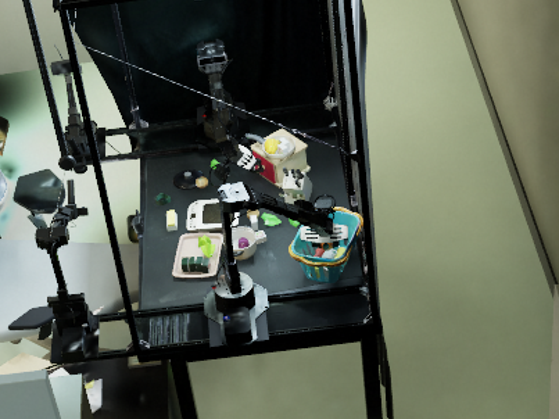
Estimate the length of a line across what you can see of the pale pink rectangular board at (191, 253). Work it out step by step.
Actual span ≈ 15.0 cm
Opposite edges: (176, 252), (218, 257)
Span in the image = √((218 − 176)² + (257 − 252)²) = 42 px
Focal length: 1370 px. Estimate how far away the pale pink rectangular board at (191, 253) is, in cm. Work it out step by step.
Depth = focal length × actual span ÷ span in the image = 1370 × 15.0 ÷ 42 = 489.3 cm
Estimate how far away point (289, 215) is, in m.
4.198
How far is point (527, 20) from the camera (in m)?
5.177
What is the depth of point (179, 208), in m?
4.860
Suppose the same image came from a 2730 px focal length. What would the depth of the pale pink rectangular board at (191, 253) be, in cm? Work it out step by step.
Depth = focal length × actual span ÷ span in the image = 2730 × 15.0 ÷ 42 = 975.0 cm
